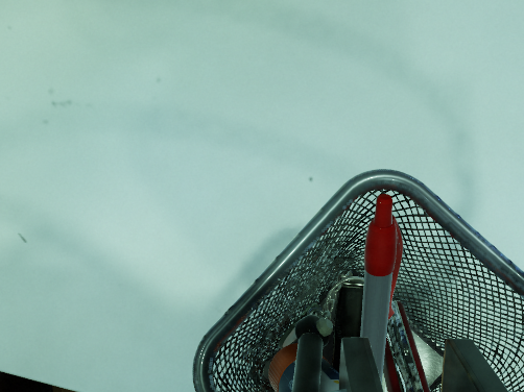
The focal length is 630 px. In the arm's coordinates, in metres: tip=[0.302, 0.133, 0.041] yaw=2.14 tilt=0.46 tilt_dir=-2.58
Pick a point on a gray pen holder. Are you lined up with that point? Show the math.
Gray pen holder: pixel (336, 205)
Spot straight below the gripper: (366, 375)
Error right in the picture ≈ -0.016 m
Error up in the picture ≈ 0.053 m
Picture right, in the arm's axes = (cos(yaw), sin(yaw)) = (cos(2.14), sin(2.14)) = (-0.539, 0.842)
Picture up, in the arm's axes = (-sin(yaw), cos(yaw)) = (-0.842, -0.539)
Move = error right × picture right + error up × picture up = -0.016 × (-0.539, 0.842) + 0.053 × (-0.842, -0.539) = (-0.036, -0.042) m
New position = tip + move = (0.302, 0.133) + (-0.036, -0.042) = (0.266, 0.091) m
Distance to move = √((-0.036)² + (-0.042)²) = 0.055 m
Lined up (within 0.02 m)? 0.055 ≥ 0.02, so no
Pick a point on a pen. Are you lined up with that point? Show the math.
Pen: pixel (382, 262)
Spot straight below the gripper: (366, 375)
Error right in the picture ≈ 0.000 m
Error up in the picture ≈ 0.038 m
Picture right, in the arm's axes = (cos(yaw), sin(yaw)) = (cos(2.14), sin(2.14)) = (-0.539, 0.842)
Picture up, in the arm's axes = (-sin(yaw), cos(yaw)) = (-0.842, -0.539)
Move = error right × picture right + error up × picture up = 0.000 × (-0.539, 0.842) + 0.038 × (-0.842, -0.539) = (-0.032, -0.020) m
New position = tip + move = (0.302, 0.133) + (-0.032, -0.020) = (0.270, 0.113) m
Distance to move = √((-0.032)² + (-0.020)²) = 0.038 m
Lined up (within 0.02 m)? 0.038 ≥ 0.02, so no
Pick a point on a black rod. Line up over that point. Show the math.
Black rod: pixel (310, 358)
Spot straight below the gripper: (366, 375)
Error right in the picture ≈ -0.022 m
Error up in the picture ≈ 0.007 m
Picture right, in the arm's axes = (cos(yaw), sin(yaw)) = (cos(2.14), sin(2.14)) = (-0.539, 0.842)
Picture up, in the arm's axes = (-sin(yaw), cos(yaw)) = (-0.842, -0.539)
Move = error right × picture right + error up × picture up = -0.022 × (-0.539, 0.842) + 0.007 × (-0.842, -0.539) = (0.006, -0.022) m
New position = tip + move = (0.302, 0.133) + (0.006, -0.022) = (0.308, 0.111) m
Distance to move = √(0.006² + (-0.022)²) = 0.023 m
Already lined up (within 0.02 m)? 0.023 ≥ 0.02, so no
